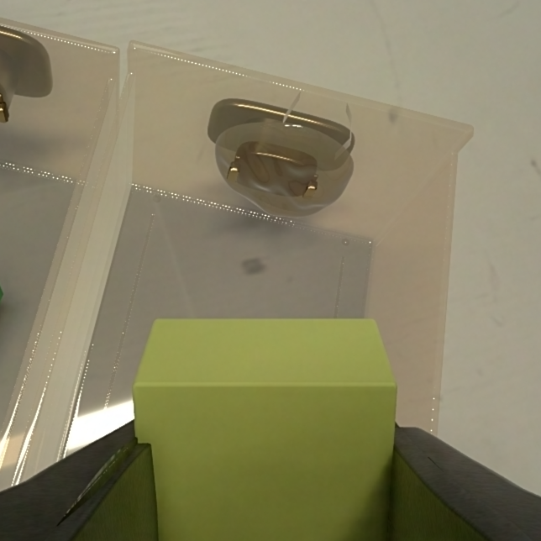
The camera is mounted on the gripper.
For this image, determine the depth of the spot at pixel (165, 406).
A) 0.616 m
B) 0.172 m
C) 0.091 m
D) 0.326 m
C
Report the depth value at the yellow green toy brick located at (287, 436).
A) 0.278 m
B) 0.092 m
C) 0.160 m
B
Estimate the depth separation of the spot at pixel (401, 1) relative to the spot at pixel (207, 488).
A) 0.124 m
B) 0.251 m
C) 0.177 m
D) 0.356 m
C
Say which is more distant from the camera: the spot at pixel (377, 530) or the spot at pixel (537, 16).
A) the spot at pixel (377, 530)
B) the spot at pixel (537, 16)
B
